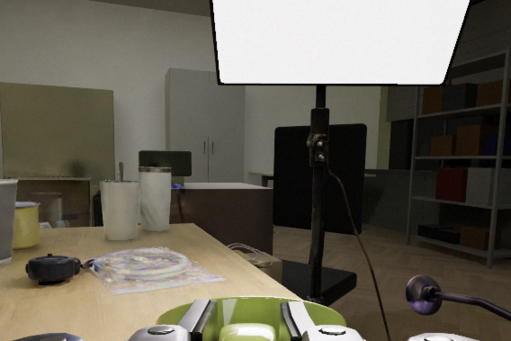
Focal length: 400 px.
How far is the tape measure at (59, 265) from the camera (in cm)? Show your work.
Physical size ≈ 4.2 cm
Opposite edges: (59, 255), (59, 283)
Apparent size = 283 − 255 = 28 px
Depth = focal length × physical size / apparent size = 400 × 4.2 / 28 = 60.0 cm
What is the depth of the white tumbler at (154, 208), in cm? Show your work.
Physical size ≈ 15.5 cm
Opposite edges: (154, 169), (154, 231)
Apparent size = 231 − 169 = 62 px
Depth = focal length × physical size / apparent size = 400 × 15.5 / 62 = 100.0 cm
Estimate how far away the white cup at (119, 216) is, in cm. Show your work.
Physical size ≈ 12.8 cm
Opposite edges: (119, 181), (119, 240)
Apparent size = 240 − 181 = 59 px
Depth = focal length × physical size / apparent size = 400 × 12.8 / 59 = 86.8 cm
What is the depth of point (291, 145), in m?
1.798
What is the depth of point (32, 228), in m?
0.780
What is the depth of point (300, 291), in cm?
139.1
